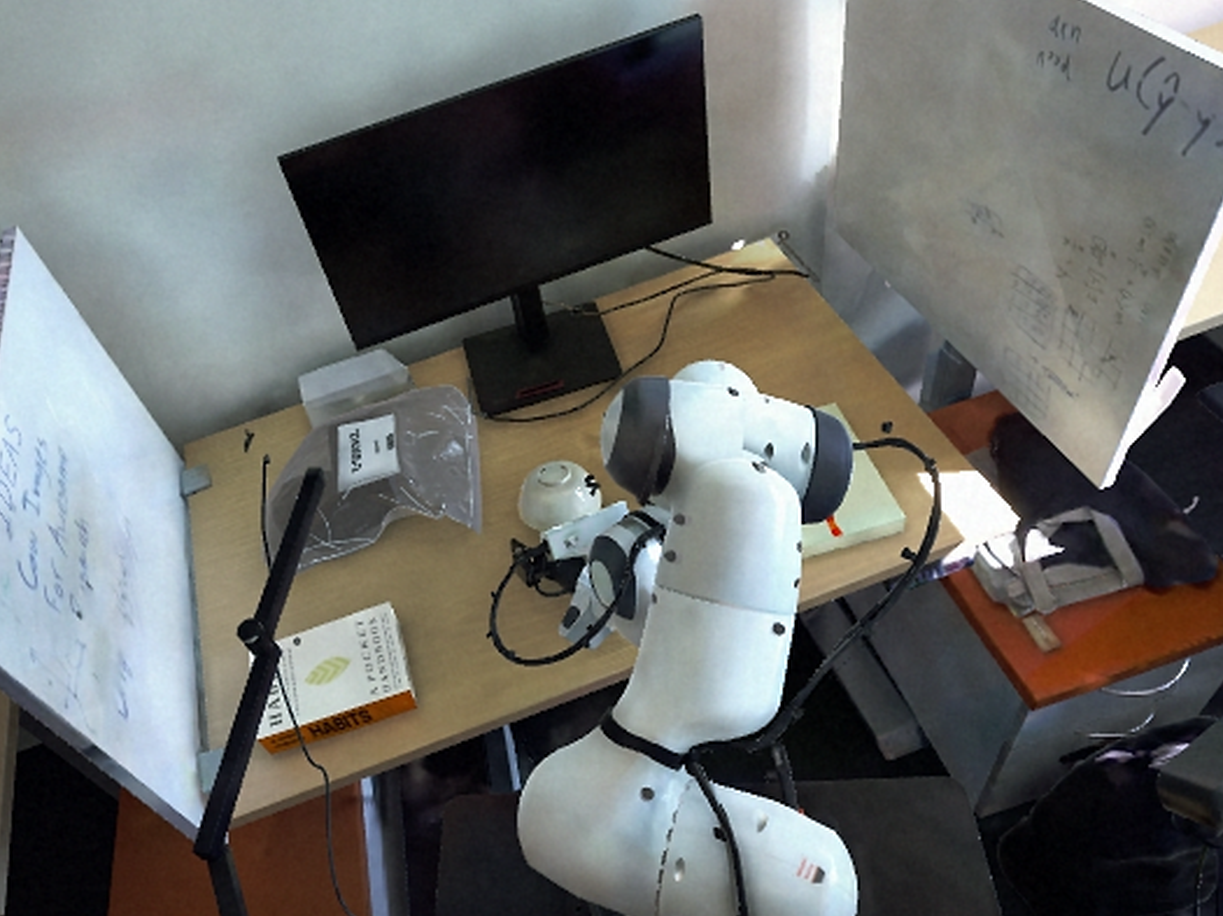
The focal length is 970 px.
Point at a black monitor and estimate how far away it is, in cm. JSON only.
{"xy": [590, 173], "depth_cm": 144.4}
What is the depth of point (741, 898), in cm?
65.5
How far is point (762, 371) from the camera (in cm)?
163.5
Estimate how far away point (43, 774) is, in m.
2.296
